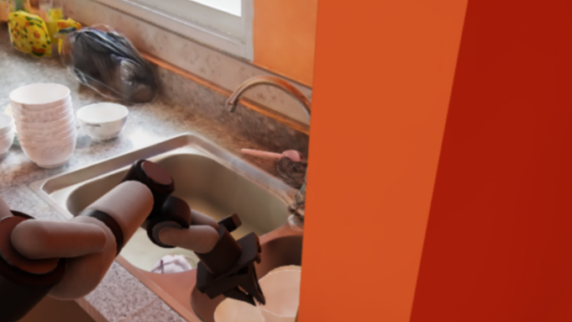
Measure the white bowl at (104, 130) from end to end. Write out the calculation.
Physical span ≈ 10.4 cm
Opposite edges: (78, 122), (125, 122)
Span in the image = 125 − 78 = 47 px
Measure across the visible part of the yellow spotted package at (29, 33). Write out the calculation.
Physical span ≈ 12.6 cm
Opposite edges: (27, 12), (31, 54)
Span in the image = √((31 − 27)² + (54 − 12)²) = 42 px
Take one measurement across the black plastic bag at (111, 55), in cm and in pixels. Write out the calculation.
Physical span ≈ 16.4 cm
Opposite edges: (89, 85), (125, 38)
Span in the image = √((125 − 89)² + (85 − 38)²) = 59 px
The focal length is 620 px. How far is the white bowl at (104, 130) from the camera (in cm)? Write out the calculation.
Distance from the camera = focal length × physical span ÷ span in the image = 620 × 10.4 ÷ 47 = 137.2 cm
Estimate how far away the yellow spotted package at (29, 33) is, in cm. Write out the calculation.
Distance from the camera = focal length × physical span ÷ span in the image = 620 × 12.6 ÷ 42 = 186.0 cm
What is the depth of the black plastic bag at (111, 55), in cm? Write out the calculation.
Distance from the camera = focal length × physical span ÷ span in the image = 620 × 16.4 ÷ 59 = 172.3 cm
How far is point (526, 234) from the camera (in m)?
0.515
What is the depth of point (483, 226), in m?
0.439
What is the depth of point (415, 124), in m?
0.353
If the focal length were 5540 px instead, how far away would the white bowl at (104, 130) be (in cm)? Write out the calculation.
Distance from the camera = focal length × physical span ÷ span in the image = 5540 × 10.4 ÷ 47 = 1225.9 cm
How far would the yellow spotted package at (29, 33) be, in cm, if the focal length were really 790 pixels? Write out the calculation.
Distance from the camera = focal length × physical span ÷ span in the image = 790 × 12.6 ÷ 42 = 237.0 cm
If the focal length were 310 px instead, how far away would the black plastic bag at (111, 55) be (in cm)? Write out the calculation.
Distance from the camera = focal length × physical span ÷ span in the image = 310 × 16.4 ÷ 59 = 86.2 cm
